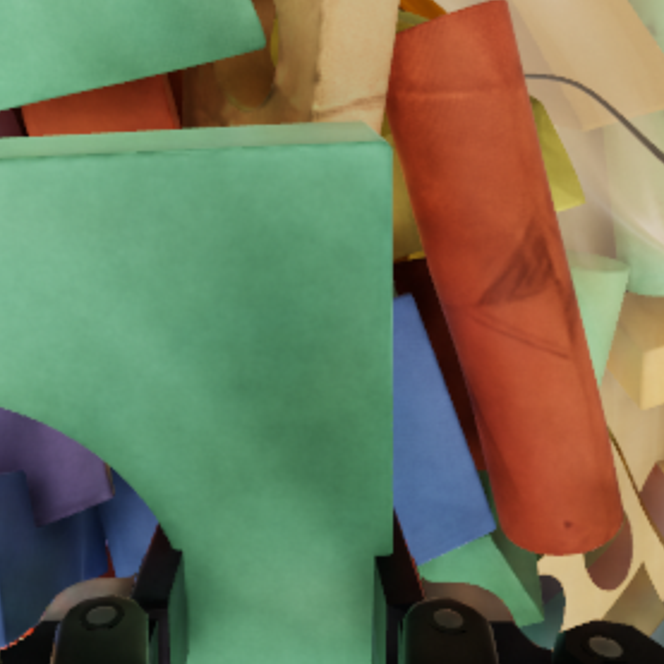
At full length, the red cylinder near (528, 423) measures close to fifteen centimetres.
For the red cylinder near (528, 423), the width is four centimetres.
